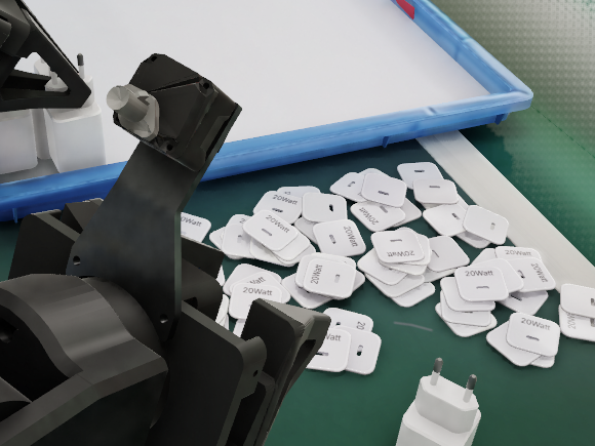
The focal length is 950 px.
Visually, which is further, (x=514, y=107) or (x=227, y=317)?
(x=514, y=107)

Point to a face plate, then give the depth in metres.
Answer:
(317, 274), 0.602 metres

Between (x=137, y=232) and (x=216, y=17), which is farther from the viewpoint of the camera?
(x=216, y=17)

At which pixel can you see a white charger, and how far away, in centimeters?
(448, 443), 46.7 centimeters

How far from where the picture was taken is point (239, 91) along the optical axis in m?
0.76

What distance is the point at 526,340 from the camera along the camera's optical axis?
58.1cm

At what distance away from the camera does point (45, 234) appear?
1.081ft

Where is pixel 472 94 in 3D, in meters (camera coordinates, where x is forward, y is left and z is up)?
(0.787, -0.144, 0.106)

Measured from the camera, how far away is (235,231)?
2.083ft

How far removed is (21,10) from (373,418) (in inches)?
12.23

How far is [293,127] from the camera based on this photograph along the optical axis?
72.8 cm

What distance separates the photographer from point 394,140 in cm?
73.9

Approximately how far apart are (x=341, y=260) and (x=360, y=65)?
0.25 m

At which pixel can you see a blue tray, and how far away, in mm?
(480,62), 795 mm

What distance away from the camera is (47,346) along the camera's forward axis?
0.871 feet

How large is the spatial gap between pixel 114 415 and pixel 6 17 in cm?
33.0

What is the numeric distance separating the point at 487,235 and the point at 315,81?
0.21 metres

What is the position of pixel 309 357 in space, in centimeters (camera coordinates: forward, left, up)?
(38.2, -0.5, -5.4)

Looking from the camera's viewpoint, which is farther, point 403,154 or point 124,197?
point 403,154

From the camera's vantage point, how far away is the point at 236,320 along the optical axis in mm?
581
